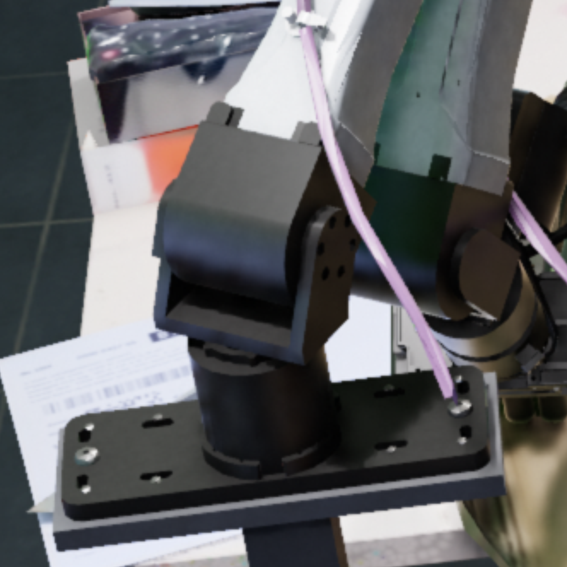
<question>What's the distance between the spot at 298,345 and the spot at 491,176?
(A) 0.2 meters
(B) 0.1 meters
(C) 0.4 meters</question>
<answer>A</answer>
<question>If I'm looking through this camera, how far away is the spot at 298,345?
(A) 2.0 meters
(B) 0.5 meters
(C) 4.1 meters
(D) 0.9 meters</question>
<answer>A</answer>
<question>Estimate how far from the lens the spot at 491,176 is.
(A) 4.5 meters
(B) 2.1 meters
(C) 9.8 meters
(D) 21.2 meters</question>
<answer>B</answer>
